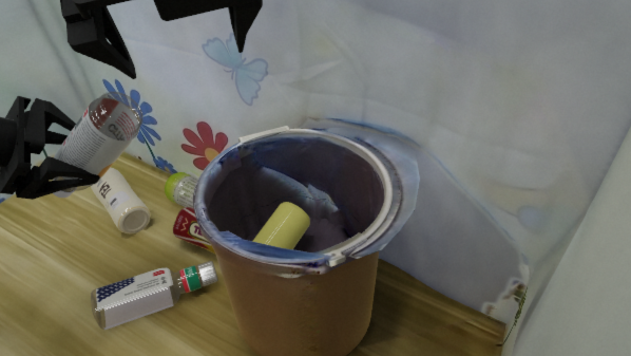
[request] Could you estimate how far the brown trash can at (319, 315) is from the camera?
(a) 59.2 cm (b) 111.5 cm
[reply] a
[request] Could you estimate how far the liner bag at (227, 200) is from the camera?
(a) 66.9 cm (b) 41.0 cm
[reply] a
[request] Could you estimate how far the point at (78, 49) is from the camera?
(a) 31.4 cm (b) 58.4 cm (c) 16.9 cm
[reply] a
